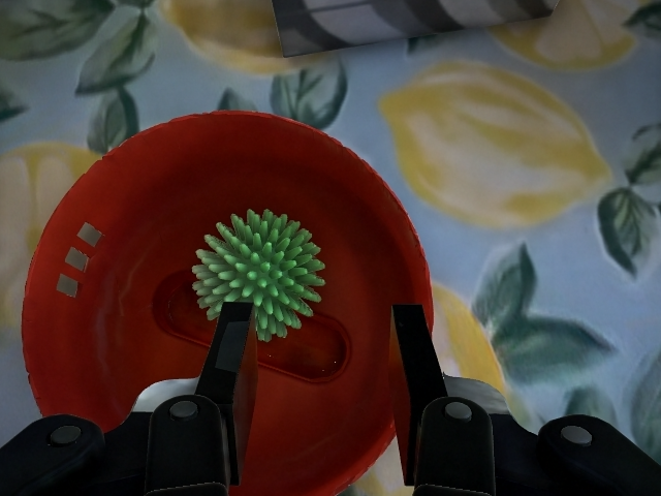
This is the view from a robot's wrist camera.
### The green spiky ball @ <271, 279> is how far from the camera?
22.0 cm

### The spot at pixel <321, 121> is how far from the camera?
28.4 cm

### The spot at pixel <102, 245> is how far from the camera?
24.4 cm

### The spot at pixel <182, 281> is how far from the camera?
26.2 cm

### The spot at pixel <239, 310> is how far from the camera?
15.4 cm

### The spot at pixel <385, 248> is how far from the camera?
24.8 cm

